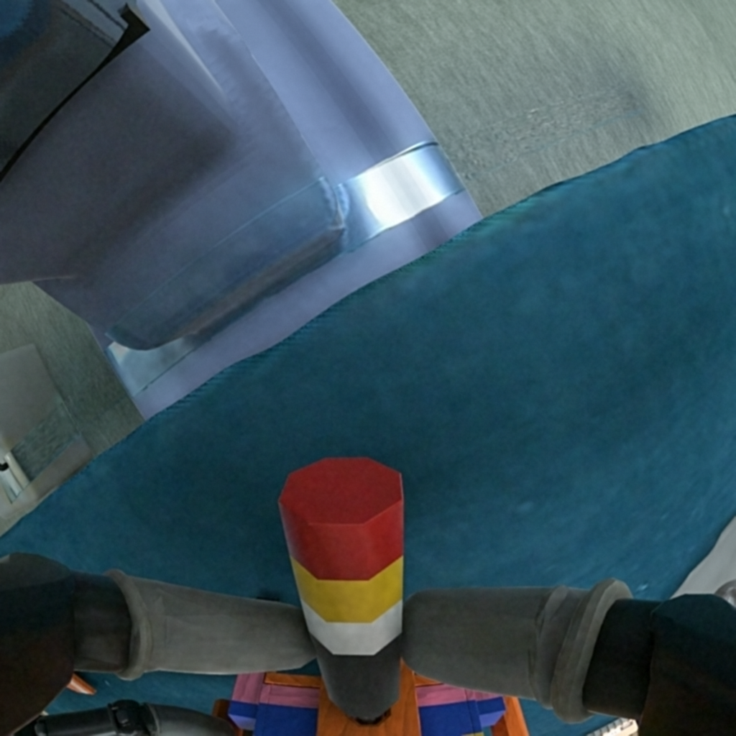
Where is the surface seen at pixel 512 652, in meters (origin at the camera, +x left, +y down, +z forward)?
(-0.020, 0.039, 0.038)

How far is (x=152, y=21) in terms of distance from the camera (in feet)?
0.300

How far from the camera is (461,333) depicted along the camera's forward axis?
0.353 feet

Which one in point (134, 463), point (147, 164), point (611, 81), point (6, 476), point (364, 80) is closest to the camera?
point (134, 463)

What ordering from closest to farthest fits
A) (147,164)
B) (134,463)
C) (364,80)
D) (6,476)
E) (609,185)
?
(609,185), (134,463), (147,164), (364,80), (6,476)

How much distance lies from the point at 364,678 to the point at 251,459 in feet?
0.265

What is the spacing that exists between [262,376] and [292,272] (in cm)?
39.3

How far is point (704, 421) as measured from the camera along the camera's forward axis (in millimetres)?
120

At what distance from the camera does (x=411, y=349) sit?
109mm

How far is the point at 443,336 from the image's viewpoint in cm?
10.8

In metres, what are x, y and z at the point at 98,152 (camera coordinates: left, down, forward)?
(0.141, -0.113, 0.135)

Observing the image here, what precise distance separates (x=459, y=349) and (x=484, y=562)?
9.0cm

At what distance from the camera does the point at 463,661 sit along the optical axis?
42 mm

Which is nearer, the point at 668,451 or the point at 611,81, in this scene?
the point at 668,451

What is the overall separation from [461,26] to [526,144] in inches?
14.75

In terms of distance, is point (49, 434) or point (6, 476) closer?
point (6, 476)

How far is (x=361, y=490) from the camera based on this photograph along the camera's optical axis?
0.152 feet

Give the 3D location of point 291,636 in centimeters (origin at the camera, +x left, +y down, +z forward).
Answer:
(1.3, 4.5, 5.1)

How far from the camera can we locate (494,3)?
619mm

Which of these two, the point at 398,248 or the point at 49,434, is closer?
the point at 398,248

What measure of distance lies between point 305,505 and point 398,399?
7.2cm

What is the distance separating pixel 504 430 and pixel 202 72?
0.241m

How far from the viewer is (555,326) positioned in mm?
108
